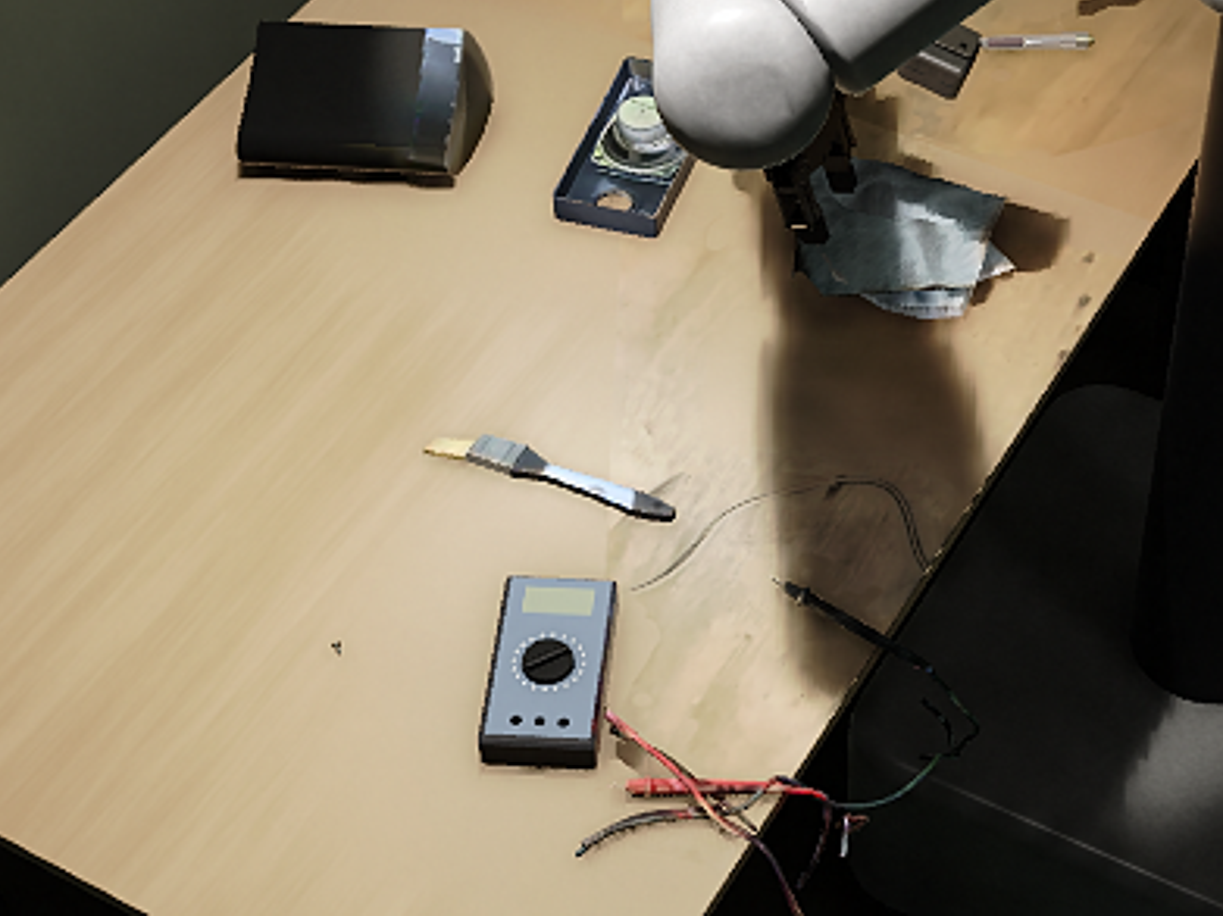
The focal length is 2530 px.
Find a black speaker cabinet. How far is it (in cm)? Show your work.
Pixel: (392, 117)
Edge pixels: (247, 92), (490, 103)
Size in the image = √((490 - 247)² + (103 - 92)²) = 243 px
True size ≈ 17.4 cm
Distance = focal length × true size / size in the image = 2530 × 17.4 / 243 = 181.2 cm
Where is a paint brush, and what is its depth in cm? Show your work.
Pixel: (520, 467)
Edge pixels: (439, 437), (675, 510)
Size in the image = √((675 - 439)² + (510 - 437)²) = 247 px
True size ≈ 16.6 cm
Distance = focal length × true size / size in the image = 2530 × 16.6 / 247 = 170.0 cm
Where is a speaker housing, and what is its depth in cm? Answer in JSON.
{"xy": [592, 189], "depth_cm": 180.0}
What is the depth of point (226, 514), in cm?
159.9
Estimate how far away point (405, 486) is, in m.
1.61
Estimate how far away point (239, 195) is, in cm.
180.6
